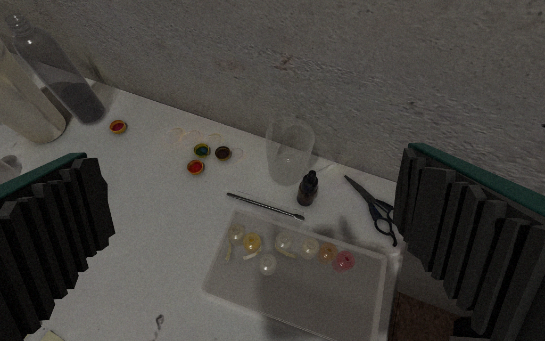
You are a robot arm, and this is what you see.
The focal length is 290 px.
The tall drinking glass seen at 288,149 sits 48.6 cm from the camera.
The camera depth at the black handled scissors seen at 371,199 is 47.2 cm.
A string stretched from the grey water bottle seen at 60,66 to the black handled scissors seen at 371,199 would measure 52.7 cm.
The estimated depth of the grey water bottle seen at 60,66 from the camera is 43.5 cm.
From the camera, point 123,172 is more distant than point 118,319 by 10.6 cm.
